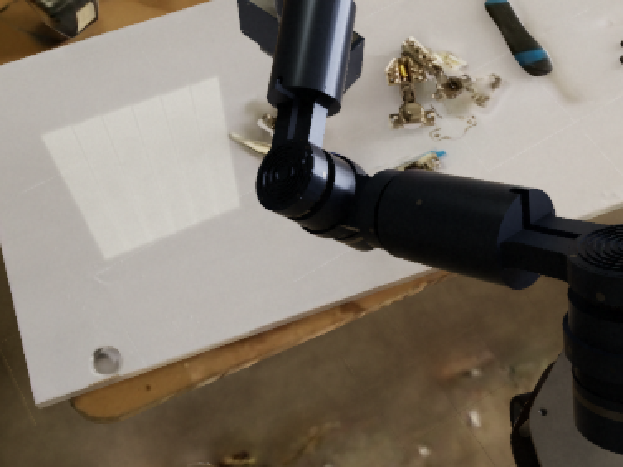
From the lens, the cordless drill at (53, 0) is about 122.6 centimeters away.
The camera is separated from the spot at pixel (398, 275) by 110.5 centimeters.
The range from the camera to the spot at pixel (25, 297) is 109.2 centimeters.
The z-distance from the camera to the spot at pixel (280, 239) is 112.7 centimeters.
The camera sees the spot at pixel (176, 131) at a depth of 119.6 centimeters.
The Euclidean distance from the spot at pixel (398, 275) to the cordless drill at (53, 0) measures 62.2 centimeters.
